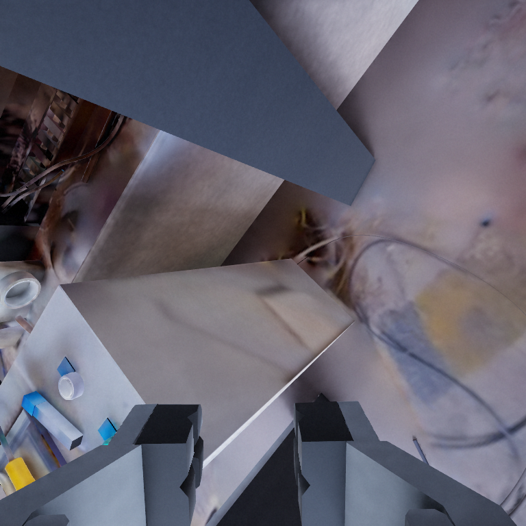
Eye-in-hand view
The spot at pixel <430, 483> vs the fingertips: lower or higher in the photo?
Lower
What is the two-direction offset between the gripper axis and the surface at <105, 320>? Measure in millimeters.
Left by 181 millimeters; down by 72 millimeters
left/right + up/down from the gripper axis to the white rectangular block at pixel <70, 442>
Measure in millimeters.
Left by 210 millimeters; down by 200 millimeters
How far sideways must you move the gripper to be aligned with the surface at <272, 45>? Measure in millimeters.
Right by 16 millimeters
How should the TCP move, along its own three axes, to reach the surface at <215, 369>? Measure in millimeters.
Left by 58 millimeters; down by 153 millimeters; forward by 378 millimeters
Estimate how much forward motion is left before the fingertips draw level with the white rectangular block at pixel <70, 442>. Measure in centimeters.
About 29.4 centimeters
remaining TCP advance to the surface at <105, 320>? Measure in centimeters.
About 33.3 centimeters
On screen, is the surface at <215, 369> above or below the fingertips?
Above
